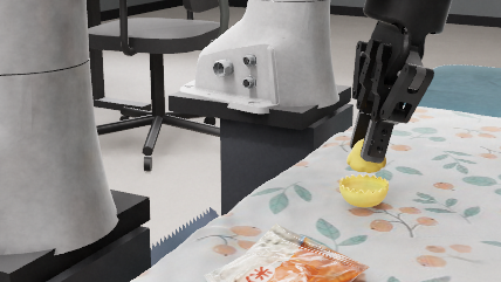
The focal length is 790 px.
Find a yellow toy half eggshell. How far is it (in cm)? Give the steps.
Location: (351, 186)
Edges: (339, 190), (388, 190)
Apparent size = 388 - 339 = 49 px
Real size ≈ 4.6 cm
Distance = focal length × real size / apparent size = 790 × 4.6 / 49 = 74.2 cm
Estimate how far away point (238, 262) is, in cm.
58.9
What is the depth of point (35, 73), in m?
0.58
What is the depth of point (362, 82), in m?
0.74
